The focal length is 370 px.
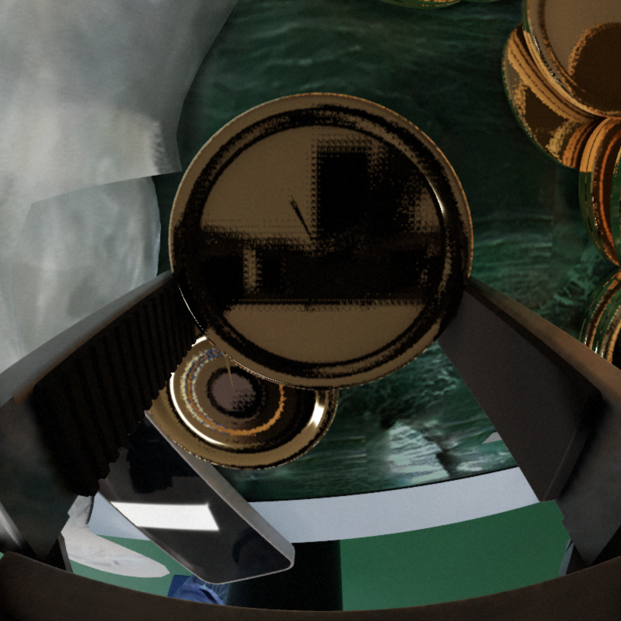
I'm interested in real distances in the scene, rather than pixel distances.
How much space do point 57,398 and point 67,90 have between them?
0.101 meters

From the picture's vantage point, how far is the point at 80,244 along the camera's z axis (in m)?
0.105

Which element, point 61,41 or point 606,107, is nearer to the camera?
point 61,41

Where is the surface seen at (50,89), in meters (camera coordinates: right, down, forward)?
(-0.078, -0.070, 0.080)

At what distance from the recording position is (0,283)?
8.9 centimetres

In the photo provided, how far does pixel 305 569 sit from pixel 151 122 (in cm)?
52.6

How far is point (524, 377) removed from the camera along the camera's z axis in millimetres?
54

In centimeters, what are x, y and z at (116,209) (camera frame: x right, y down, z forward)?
(-6.9, -3.8, 11.8)

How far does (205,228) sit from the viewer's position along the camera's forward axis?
85 millimetres

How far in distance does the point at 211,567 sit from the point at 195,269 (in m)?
0.211

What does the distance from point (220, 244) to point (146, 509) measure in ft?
0.573

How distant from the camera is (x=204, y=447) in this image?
0.134 metres

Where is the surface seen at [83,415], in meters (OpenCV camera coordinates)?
(-0.034, 0.015, 0.046)

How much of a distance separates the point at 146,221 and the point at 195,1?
88 mm

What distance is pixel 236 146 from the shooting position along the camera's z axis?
0.077 meters

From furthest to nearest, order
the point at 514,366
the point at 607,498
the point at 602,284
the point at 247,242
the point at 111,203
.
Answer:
the point at 602,284
the point at 111,203
the point at 247,242
the point at 514,366
the point at 607,498

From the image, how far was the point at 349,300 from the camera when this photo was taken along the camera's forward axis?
88mm

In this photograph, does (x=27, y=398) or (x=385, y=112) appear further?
(x=385, y=112)

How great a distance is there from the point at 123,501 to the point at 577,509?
220 mm

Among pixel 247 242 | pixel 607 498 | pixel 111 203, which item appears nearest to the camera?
pixel 607 498

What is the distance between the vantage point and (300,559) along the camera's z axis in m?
0.436

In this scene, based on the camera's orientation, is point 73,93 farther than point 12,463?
Yes

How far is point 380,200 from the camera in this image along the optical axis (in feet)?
0.263
